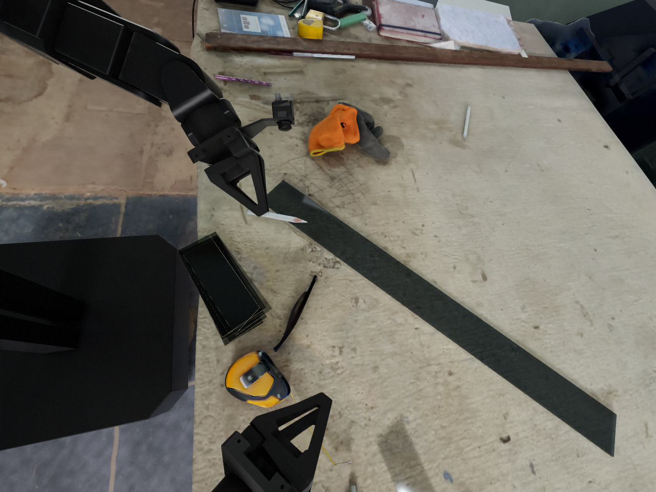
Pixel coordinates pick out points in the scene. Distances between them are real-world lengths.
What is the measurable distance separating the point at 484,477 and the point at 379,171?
0.56 meters

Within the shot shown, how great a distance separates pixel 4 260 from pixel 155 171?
0.68 m

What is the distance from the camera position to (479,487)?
0.40 m

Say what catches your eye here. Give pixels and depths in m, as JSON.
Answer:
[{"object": "long dark flat strip", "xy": [597, 424], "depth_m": 0.471}, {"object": "long brown bar", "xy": [308, 46], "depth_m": 0.720}, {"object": "orange tape measure", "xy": [267, 388], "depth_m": 0.372}]

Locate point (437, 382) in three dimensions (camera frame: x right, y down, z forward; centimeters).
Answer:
(17.8, 22.2, 45.1)

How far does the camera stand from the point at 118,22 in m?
0.34

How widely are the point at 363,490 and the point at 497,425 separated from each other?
0.24 metres

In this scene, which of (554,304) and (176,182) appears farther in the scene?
(176,182)

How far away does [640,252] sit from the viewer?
67.3cm

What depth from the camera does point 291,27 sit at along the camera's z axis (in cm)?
76.6

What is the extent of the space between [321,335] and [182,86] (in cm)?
38.7

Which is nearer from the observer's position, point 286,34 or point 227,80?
point 227,80

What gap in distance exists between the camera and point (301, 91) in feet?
2.19

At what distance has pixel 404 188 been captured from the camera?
60.7 centimetres

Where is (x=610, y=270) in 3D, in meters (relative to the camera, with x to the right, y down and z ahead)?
(0.640, 0.056, 0.628)

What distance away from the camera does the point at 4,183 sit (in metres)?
1.22

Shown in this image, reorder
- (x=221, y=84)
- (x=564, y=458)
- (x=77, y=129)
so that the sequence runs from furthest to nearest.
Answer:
(x=77, y=129) > (x=221, y=84) > (x=564, y=458)

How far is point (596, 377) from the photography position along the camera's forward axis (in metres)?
0.51
